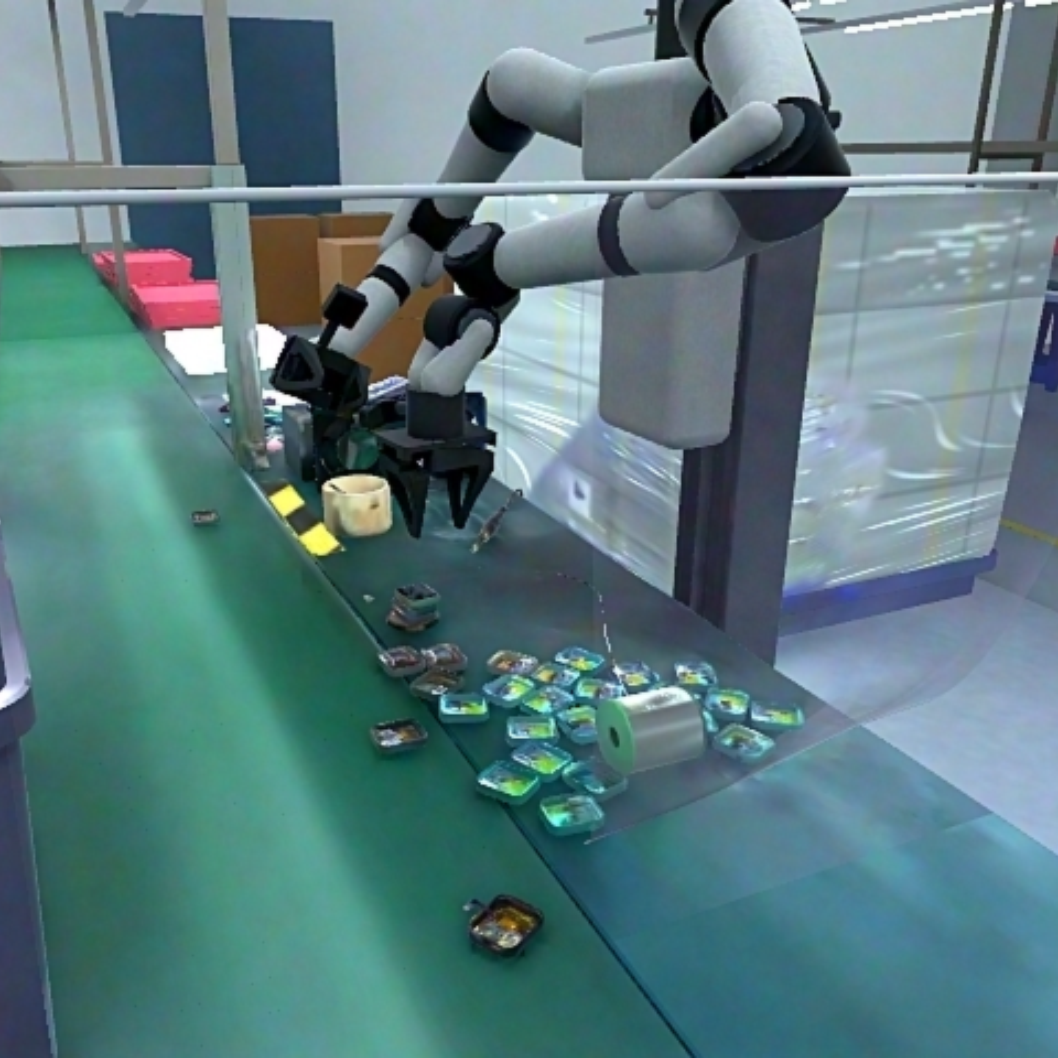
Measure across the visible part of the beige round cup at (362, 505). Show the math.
Physical span ≈ 8.4 cm
Edges: (324, 508), (389, 504)
Span in the image = √((389 - 324)² + (508 - 504)²) = 65 px
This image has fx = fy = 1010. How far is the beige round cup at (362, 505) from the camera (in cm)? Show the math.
Distance = focal length · physical span / span in the image = 1010 · 8.4 / 65 = 130.5 cm
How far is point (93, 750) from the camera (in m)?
0.842
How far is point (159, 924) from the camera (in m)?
0.651
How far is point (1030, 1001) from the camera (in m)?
0.584
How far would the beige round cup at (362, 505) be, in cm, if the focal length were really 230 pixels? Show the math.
Distance = focal length · physical span / span in the image = 230 · 8.4 / 65 = 29.7 cm
